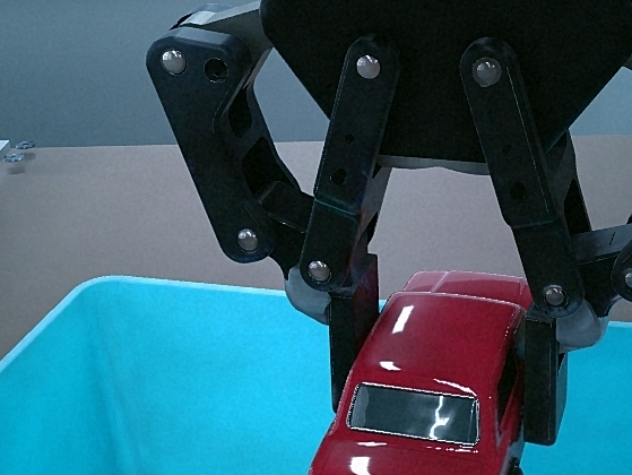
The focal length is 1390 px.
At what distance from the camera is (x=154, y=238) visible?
0.83 metres

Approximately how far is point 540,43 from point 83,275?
53.1cm

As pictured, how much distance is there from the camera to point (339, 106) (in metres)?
0.31

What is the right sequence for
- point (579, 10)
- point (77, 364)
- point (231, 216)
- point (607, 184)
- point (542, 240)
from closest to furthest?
point (579, 10)
point (542, 240)
point (231, 216)
point (77, 364)
point (607, 184)

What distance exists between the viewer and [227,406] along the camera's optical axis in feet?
1.80

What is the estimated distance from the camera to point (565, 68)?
29.3 centimetres

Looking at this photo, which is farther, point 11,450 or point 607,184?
point 607,184

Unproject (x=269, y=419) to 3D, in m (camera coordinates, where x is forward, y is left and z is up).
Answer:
(0.546, 0.018, -0.071)

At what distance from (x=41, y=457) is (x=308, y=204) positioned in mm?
213

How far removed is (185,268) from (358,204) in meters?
0.48

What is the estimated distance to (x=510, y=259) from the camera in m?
0.77

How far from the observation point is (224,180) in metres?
0.33

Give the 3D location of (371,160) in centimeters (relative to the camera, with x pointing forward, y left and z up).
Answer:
(31.1, -1.2, 1.7)

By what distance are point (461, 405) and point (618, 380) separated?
19.2 centimetres

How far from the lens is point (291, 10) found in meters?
0.31

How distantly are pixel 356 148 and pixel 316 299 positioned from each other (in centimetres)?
4.6

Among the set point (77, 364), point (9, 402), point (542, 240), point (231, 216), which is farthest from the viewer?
point (77, 364)

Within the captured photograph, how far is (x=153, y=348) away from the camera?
21.74 inches

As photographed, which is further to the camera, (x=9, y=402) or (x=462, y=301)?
(x=9, y=402)

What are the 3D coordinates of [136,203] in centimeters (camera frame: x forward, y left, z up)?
(87.8, 11.3, 2.2)

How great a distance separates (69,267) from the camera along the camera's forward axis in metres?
0.80

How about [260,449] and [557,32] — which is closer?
[557,32]
